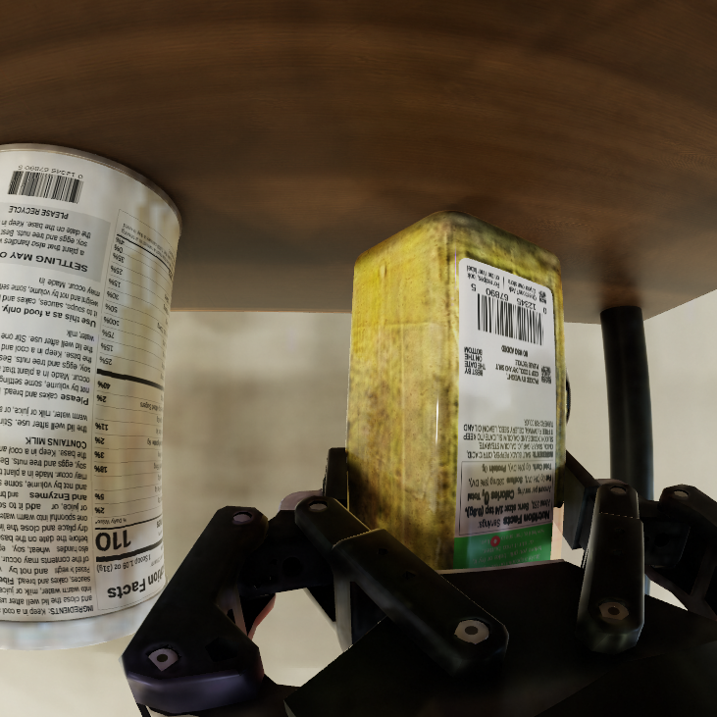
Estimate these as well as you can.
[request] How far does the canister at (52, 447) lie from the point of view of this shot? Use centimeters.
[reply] 10.6 cm
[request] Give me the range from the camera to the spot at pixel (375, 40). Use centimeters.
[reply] 8.7 cm
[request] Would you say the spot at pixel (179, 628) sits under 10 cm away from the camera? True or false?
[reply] True
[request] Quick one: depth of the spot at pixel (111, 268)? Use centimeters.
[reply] 12.6 cm
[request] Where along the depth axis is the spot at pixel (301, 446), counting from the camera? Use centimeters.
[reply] 38.5 cm
